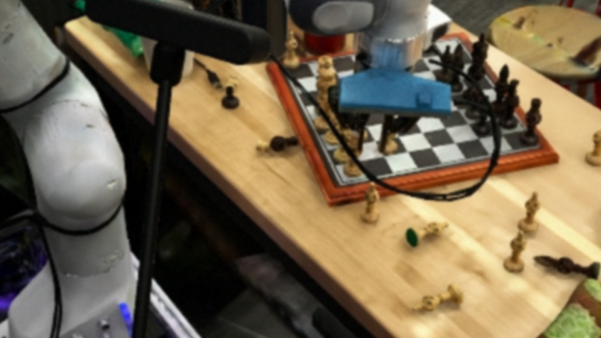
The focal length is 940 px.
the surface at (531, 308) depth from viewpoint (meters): 1.26
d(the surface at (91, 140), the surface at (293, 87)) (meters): 0.59
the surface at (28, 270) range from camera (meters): 1.43
